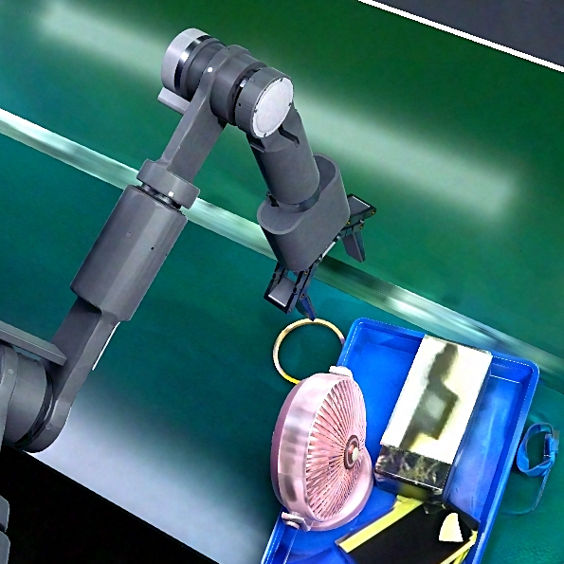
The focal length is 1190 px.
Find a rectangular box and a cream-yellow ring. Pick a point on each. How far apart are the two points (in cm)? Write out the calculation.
Rectangular box: pixel (429, 403), depth ≈ 124.3 cm
Cream-yellow ring: pixel (336, 329), depth ≈ 137.5 cm
Offset in the image plane ≈ 11.6 cm
Depth offset = 137.5 - 124.3 = 13.2 cm
Distance = √(offset in the image plane² + depth offset²) = √(11.6² + 13.2²) = 17.6 cm
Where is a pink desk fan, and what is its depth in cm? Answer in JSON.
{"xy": [328, 415], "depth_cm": 117.6}
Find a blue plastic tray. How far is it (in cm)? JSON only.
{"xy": [288, 561], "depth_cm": 126.1}
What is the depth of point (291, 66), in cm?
155.2
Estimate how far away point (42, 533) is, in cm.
217.2
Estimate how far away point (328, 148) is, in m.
1.487
